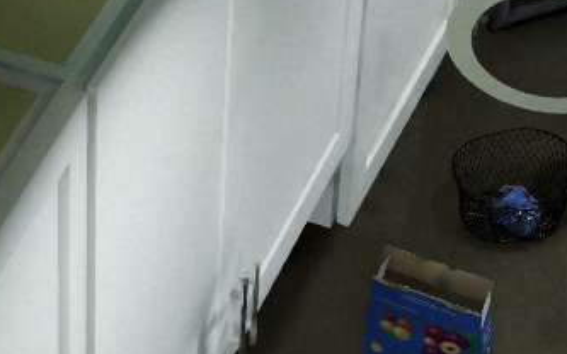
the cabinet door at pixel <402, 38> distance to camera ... 4.02 m
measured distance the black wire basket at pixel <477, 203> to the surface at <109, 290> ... 1.60 m
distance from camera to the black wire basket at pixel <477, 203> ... 4.56 m
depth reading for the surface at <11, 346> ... 2.83 m
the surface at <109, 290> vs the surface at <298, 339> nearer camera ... the surface at <109, 290>
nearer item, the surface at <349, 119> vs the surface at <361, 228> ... the surface at <349, 119>
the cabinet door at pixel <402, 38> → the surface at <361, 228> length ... 0.68 m
